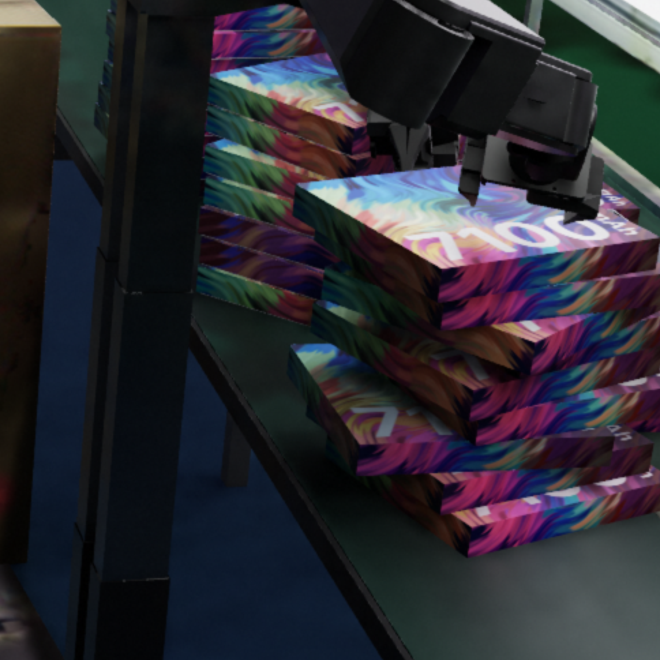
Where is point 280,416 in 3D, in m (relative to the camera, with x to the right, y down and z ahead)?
(-0.057, 0.100, 2.607)

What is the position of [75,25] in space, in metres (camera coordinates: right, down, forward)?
(-0.463, -0.555, 4.113)

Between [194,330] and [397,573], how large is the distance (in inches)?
25.31

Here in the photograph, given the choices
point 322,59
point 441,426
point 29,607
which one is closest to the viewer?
point 441,426

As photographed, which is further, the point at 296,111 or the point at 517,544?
the point at 296,111

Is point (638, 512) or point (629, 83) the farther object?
point (629, 83)

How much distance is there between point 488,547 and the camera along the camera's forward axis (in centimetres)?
234.1

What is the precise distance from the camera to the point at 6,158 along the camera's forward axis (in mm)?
3463

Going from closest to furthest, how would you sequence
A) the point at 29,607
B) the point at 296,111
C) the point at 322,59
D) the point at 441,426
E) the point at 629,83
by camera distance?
1. the point at 441,426
2. the point at 296,111
3. the point at 322,59
4. the point at 29,607
5. the point at 629,83

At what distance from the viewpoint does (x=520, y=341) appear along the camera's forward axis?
2.232 meters

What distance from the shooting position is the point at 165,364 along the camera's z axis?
7.993ft

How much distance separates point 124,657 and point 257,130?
28.33 inches

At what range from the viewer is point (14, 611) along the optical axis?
3.567 metres

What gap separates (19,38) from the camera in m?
3.396

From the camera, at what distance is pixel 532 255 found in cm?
224.2

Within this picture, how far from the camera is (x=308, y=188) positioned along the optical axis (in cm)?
236.2

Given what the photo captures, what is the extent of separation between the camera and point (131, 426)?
245.3 centimetres

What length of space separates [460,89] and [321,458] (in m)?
0.747

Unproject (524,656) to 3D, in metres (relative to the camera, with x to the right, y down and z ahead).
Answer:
(0.185, 0.310, 2.154)

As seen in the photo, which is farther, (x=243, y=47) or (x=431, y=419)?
(x=243, y=47)

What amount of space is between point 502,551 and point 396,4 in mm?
759

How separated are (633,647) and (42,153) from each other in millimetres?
1593

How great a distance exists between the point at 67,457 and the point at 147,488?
5.509 feet
